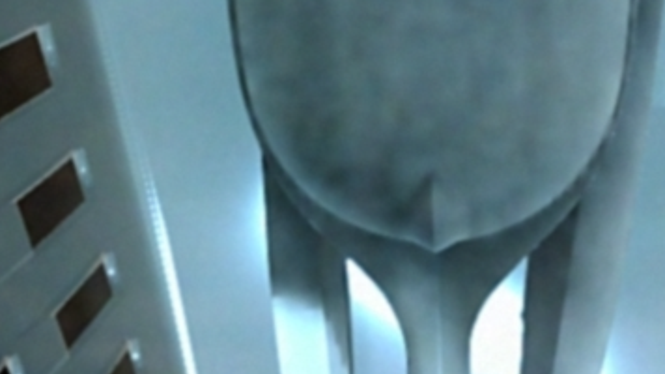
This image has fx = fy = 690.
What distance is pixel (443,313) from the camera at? 8.2 centimetres
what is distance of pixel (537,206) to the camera 6.8 centimetres
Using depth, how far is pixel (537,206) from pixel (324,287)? 3.6 centimetres
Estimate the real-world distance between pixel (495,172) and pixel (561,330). 3.0 centimetres
